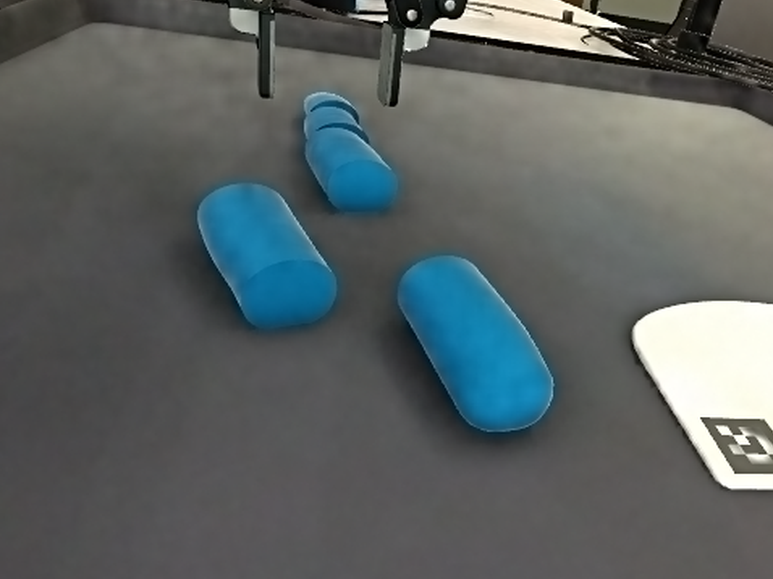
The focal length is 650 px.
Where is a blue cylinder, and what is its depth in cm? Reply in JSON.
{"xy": [495, 385], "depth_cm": 15.9}
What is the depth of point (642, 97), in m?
0.63
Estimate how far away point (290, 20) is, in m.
0.56
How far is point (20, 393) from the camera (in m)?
0.15
